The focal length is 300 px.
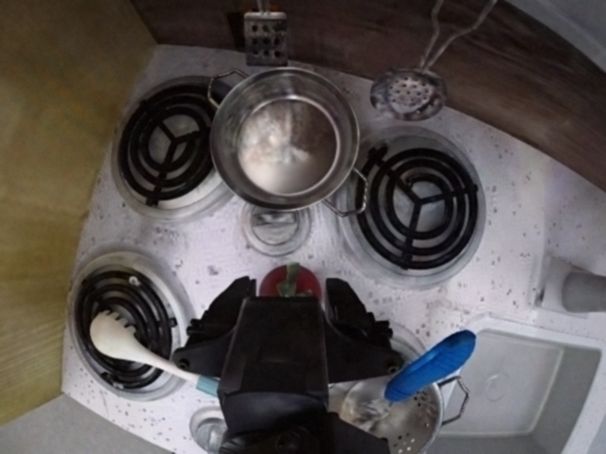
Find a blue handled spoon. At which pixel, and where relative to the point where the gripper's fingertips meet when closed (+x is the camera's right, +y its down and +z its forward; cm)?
(455,353), offset (8.8, 2.8, -4.3)

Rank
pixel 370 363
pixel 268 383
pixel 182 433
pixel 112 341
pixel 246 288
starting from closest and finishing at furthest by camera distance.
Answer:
1. pixel 268 383
2. pixel 370 363
3. pixel 246 288
4. pixel 112 341
5. pixel 182 433

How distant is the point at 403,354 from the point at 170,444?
226mm

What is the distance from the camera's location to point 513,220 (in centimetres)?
23.0

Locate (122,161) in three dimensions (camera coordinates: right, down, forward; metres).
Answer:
(-0.150, -0.055, 0.214)

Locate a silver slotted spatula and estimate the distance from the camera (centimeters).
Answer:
(271, 46), 16.1 centimeters

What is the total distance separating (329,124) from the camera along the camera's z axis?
21.6 cm

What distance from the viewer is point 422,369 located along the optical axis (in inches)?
5.72

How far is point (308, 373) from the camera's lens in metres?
0.072

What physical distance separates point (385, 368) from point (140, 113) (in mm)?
261

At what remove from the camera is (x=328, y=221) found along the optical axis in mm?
229

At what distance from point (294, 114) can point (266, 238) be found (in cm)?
9.6

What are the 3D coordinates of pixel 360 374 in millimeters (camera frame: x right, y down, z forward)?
(25, 63, 117)

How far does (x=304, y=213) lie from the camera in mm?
224

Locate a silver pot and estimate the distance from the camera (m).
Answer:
(318, 137), 0.216 m

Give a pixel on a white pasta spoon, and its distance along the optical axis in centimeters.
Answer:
(101, 333), 18.1 centimeters

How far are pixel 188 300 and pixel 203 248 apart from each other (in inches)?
1.73

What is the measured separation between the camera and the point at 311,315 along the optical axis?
9.6 cm

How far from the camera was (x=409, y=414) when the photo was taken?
181 millimetres

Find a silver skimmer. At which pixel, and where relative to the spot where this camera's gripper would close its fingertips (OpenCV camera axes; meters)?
(387, 103), offset (0.060, -0.116, -0.006)

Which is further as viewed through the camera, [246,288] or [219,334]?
[246,288]
